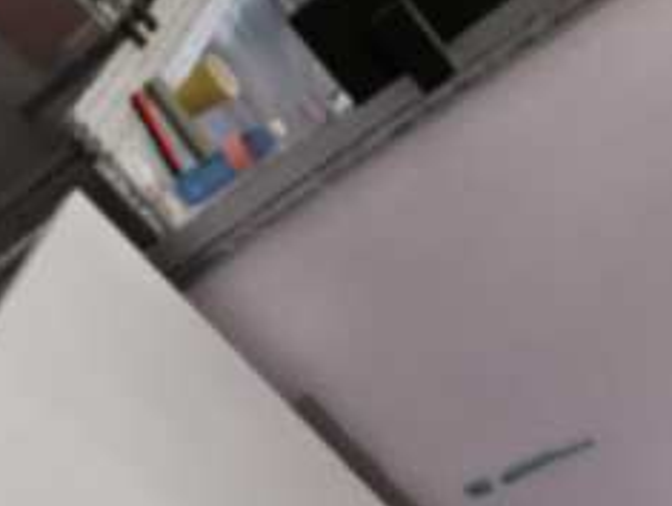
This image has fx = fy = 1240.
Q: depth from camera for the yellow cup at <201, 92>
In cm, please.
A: 226 centimeters
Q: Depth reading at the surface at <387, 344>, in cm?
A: 211 centimeters
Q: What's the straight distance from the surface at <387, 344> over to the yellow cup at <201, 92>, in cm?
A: 57 centimeters
